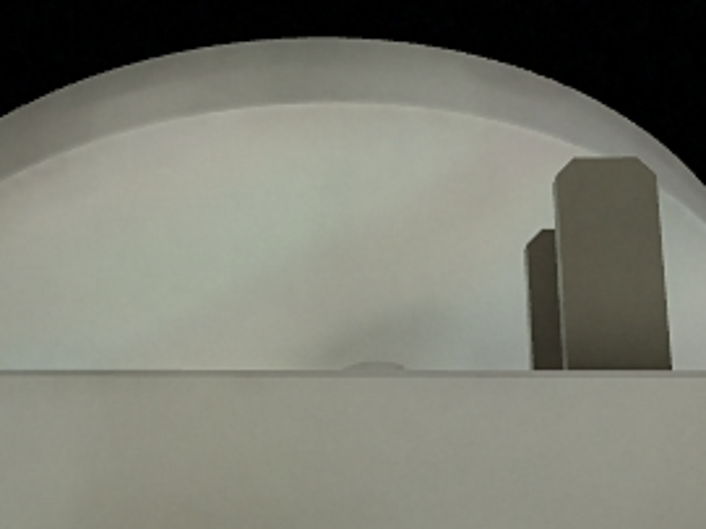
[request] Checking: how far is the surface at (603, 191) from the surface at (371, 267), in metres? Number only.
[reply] 0.097
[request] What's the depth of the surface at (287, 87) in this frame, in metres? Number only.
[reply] 0.171
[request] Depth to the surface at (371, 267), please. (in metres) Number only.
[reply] 0.188
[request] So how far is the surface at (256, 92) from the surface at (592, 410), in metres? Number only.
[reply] 0.099
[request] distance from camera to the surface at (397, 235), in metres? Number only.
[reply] 0.185
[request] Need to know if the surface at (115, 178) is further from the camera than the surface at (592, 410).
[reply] Yep
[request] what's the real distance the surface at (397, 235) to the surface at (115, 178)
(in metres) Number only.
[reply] 0.037
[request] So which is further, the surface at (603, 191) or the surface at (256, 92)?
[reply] surface at (256, 92)
